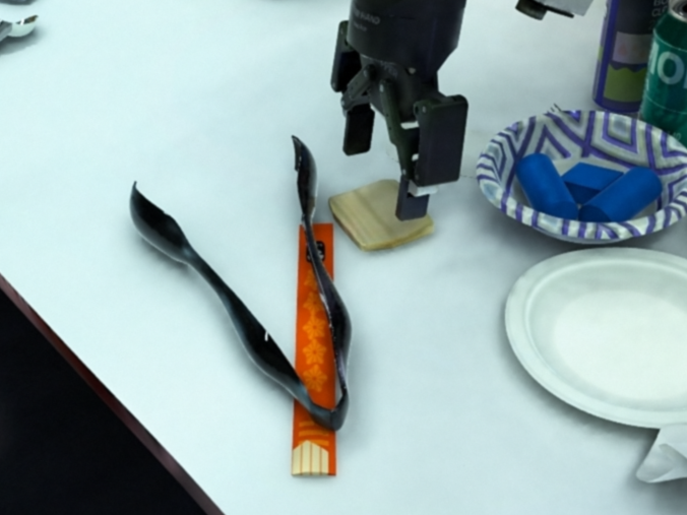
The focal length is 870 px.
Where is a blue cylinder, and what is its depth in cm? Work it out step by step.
Pixel: (642, 181)
Endpoints: (608, 186), (633, 218)
Size in pixels = √((633 - 608)² + (218 - 186)²) = 41 px
Real size ≈ 2.8 cm
Distance from the camera = focal length · real size / size in pixels = 870 · 2.8 / 41 = 59.4 cm
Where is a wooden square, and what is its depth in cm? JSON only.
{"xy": [371, 211], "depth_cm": 66.8}
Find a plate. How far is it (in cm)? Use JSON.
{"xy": [678, 365], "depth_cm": 52.9}
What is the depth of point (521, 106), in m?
0.764
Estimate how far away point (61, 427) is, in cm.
150.1
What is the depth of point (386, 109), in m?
0.584
